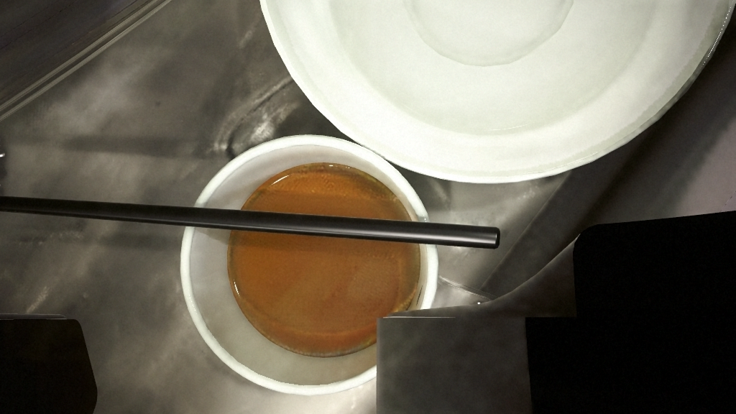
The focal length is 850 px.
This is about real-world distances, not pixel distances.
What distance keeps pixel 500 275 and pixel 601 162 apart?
0.201 ft

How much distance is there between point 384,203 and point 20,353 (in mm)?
253

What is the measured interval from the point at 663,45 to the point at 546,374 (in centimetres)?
28.9

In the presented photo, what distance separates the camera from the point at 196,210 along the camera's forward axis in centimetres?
28.8

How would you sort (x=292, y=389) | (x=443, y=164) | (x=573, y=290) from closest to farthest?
(x=573, y=290)
(x=292, y=389)
(x=443, y=164)

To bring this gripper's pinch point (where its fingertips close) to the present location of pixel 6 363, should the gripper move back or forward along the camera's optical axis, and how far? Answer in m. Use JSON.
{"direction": "back", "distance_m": 0.021}

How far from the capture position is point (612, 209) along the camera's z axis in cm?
30.9

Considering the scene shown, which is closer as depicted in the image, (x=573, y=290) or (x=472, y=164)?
(x=573, y=290)

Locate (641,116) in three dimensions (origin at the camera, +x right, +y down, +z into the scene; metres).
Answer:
(0.095, -0.032, 0.296)

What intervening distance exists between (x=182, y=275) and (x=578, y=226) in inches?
6.00

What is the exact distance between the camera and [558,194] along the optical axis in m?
0.347

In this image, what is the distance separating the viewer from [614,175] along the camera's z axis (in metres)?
0.336

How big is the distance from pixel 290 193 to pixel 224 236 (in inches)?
1.18

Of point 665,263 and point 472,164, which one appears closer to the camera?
point 665,263

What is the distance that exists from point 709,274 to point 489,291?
0.332 m

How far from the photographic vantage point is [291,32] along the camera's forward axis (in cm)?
31.5

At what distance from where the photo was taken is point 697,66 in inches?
10.94

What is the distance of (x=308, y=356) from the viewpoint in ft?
1.062

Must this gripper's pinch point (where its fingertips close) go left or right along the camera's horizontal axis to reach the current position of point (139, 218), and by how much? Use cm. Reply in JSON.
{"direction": "left", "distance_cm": 6.4}

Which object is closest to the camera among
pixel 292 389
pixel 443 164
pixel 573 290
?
pixel 573 290

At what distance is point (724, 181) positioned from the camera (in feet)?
0.749

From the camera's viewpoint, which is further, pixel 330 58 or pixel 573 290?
pixel 330 58

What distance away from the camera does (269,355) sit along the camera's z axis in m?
0.312

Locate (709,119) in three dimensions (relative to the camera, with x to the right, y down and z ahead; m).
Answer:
(0.111, -0.028, 0.277)

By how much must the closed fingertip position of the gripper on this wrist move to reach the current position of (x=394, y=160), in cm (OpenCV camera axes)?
(2.3, -3.1, 20.0)

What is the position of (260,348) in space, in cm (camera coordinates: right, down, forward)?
(-4.0, 5.2, 31.4)

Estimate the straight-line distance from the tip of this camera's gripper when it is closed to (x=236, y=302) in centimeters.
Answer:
24.0
